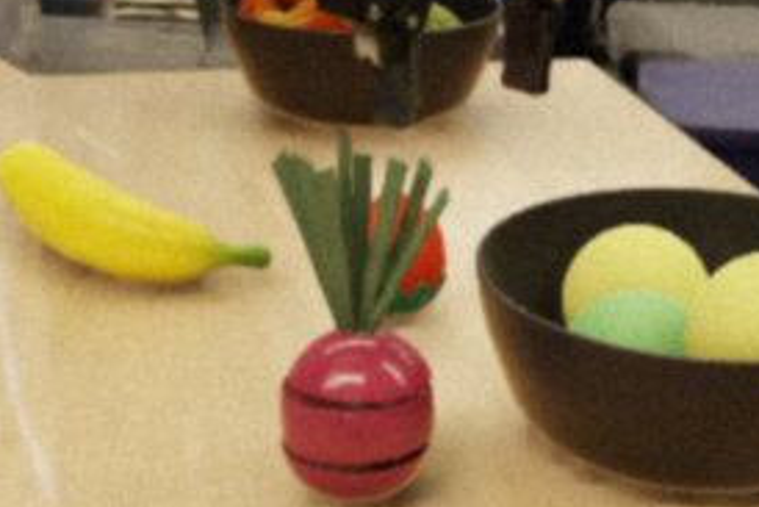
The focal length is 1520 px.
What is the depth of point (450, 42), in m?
0.877
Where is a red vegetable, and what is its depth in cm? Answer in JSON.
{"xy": [344, 253], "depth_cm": 48.4}
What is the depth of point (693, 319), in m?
0.508
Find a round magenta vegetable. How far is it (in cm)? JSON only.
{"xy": [367, 441], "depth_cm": 49.0}
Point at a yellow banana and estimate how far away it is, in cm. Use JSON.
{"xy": [92, 239], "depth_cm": 66.9}
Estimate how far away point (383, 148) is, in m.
0.878
